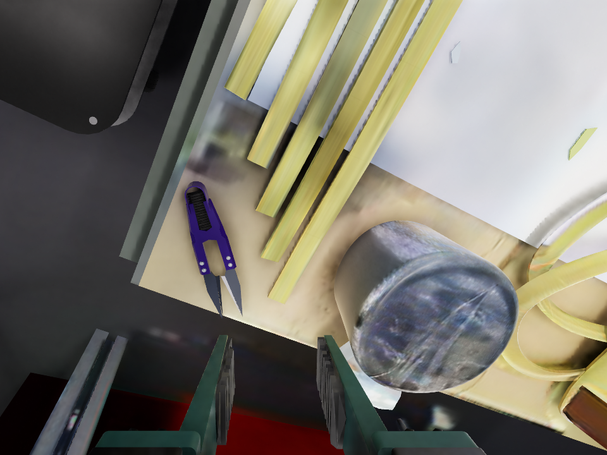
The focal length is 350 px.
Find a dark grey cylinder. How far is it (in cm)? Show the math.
Position in the image: (408, 327)
Opposite edges: (373, 226), (464, 382)
Span in the image = √((464 − 373)² + (382 − 226)²) = 181 px
Physical span ≈ 11.6 cm
Distance = focal length × physical span / span in the image = 350 × 11.6 / 181 = 22.4 cm
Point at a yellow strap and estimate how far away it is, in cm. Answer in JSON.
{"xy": [260, 46], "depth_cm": 19.9}
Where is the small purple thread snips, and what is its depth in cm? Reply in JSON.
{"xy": [204, 229], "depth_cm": 23.7}
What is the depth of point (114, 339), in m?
1.170
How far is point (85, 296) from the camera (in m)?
1.098
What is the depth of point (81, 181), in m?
0.961
